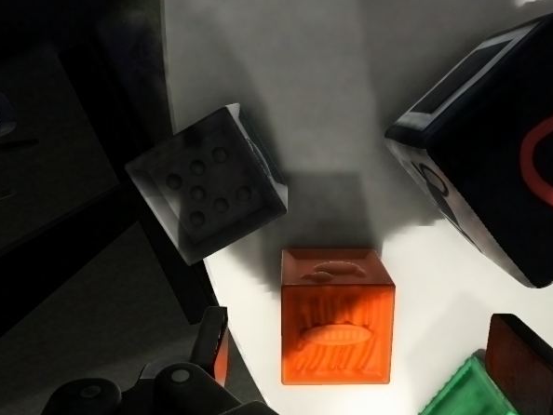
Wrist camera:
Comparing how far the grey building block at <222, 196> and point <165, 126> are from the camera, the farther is point <165, 126>.
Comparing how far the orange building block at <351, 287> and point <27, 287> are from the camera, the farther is point <27, 287>.
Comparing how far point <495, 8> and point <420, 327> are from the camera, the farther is point <420, 327>.
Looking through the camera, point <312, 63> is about 24.6 centimeters away.
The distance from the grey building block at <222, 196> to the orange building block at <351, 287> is 7.3 centimeters.
